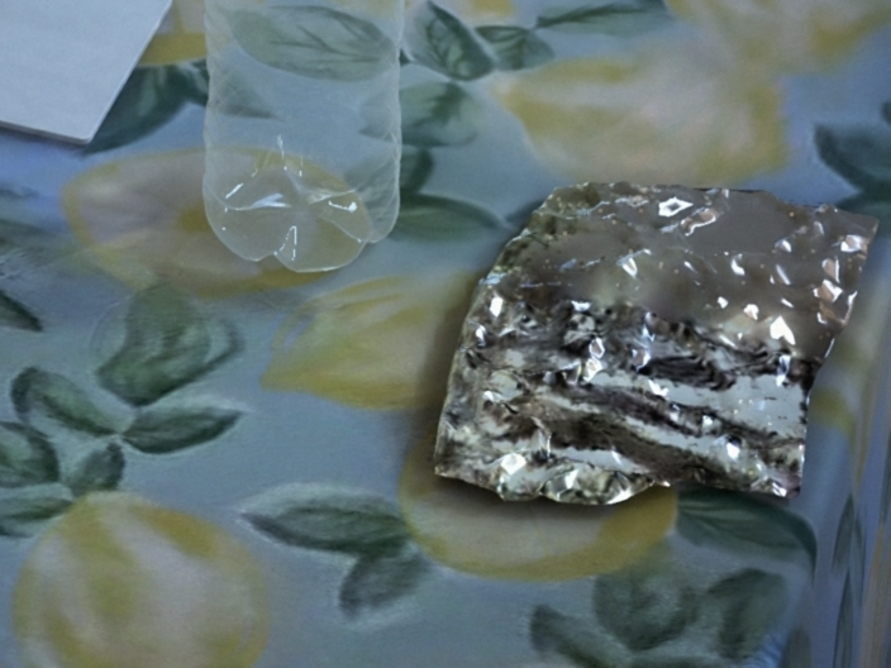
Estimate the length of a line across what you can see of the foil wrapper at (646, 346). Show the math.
Physical size ≈ 9.8 cm
Edges: (467, 310), (813, 381)
Size in pixels = √((813 - 467)² + (381 - 310)²) = 353 px
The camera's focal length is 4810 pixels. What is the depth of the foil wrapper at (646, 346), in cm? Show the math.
Distance from the camera = focal length · physical size / size in pixels = 4810 · 9.8 / 353 = 133.5 cm
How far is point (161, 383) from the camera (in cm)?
133.8
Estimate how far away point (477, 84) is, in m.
1.447
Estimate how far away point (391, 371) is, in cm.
134.2
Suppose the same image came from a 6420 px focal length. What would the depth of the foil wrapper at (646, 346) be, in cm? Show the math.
Distance from the camera = focal length · physical size / size in pixels = 6420 · 9.8 / 353 = 178.2 cm
